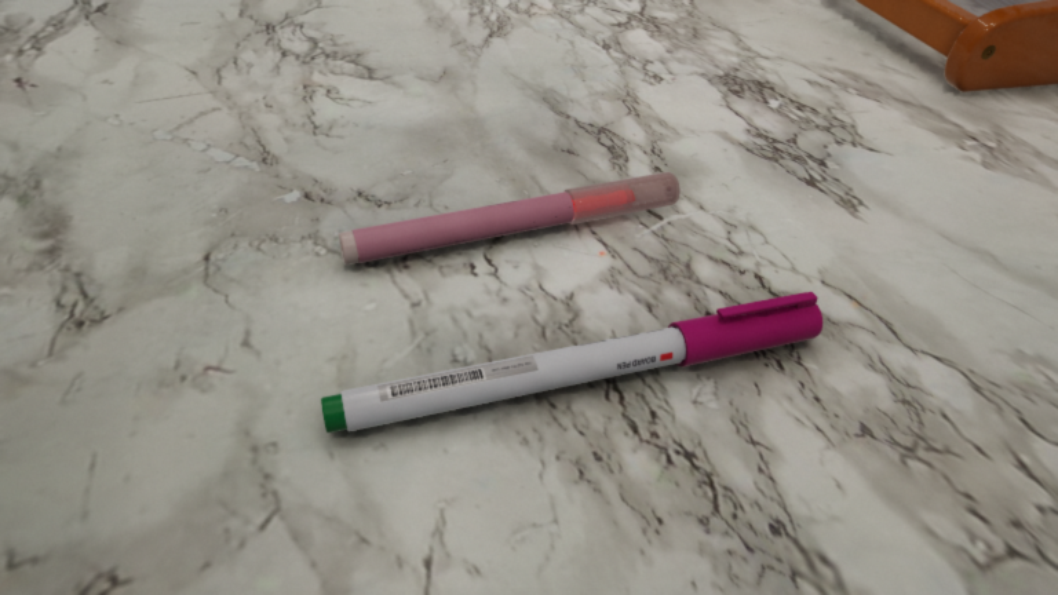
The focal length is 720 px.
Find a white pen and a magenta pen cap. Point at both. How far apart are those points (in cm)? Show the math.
White pen: pixel (517, 383), depth ≈ 18.7 cm
Magenta pen cap: pixel (779, 316), depth ≈ 20.6 cm
Difference across the image ≈ 7.7 cm
Depth difference = 20.6 - 18.7 = 1.9 cm
Total distance = sqrt(difference across the image^2 + depth difference^2) = sqrt(7.7^2 + 1.9^2) = 7.9 cm
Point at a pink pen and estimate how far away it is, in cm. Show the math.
Pixel: (448, 226)
Edge pixels: (340, 249), (574, 206)
Size in pixels = sqrt((574 - 340)^2 + (249 - 206)^2) = 238 px
Actual size ≈ 7.9 cm
Depth = focal length * actual size / size in pixels = 720 * 7.9 / 238 = 23.9 cm
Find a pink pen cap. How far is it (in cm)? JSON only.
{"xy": [608, 193], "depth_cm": 24.9}
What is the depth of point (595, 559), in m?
0.161
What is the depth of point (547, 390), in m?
0.197
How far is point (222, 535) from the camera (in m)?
0.160
